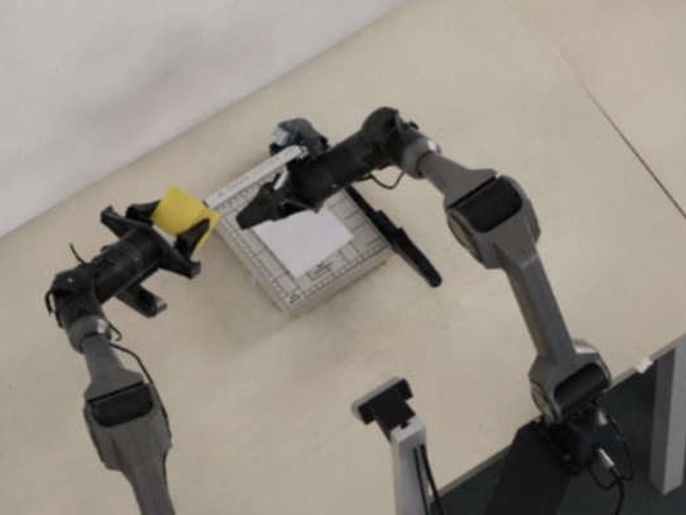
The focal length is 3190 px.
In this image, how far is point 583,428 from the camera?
13.974 feet

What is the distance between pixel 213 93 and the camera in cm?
462.0

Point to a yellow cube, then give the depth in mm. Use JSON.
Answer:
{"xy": [178, 210], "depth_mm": 4363}

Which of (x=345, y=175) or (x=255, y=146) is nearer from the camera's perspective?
(x=345, y=175)

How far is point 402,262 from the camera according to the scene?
4.532 meters

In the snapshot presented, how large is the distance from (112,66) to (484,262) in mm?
647

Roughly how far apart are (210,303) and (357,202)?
0.833 ft

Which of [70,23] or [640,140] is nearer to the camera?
[70,23]

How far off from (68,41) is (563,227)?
0.766 meters

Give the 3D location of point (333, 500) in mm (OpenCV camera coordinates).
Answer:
(-12, 331, 4358)

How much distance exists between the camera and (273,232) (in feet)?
14.841

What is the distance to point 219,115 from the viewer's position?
466.6 cm

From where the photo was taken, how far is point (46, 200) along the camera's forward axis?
180.40 inches

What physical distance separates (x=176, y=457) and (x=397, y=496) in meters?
0.490

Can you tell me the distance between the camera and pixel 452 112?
4647 mm

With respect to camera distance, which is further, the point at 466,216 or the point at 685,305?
the point at 685,305

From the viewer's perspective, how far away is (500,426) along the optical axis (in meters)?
4.399

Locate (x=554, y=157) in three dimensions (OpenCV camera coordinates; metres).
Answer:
(0.304, -0.144, 4.602)
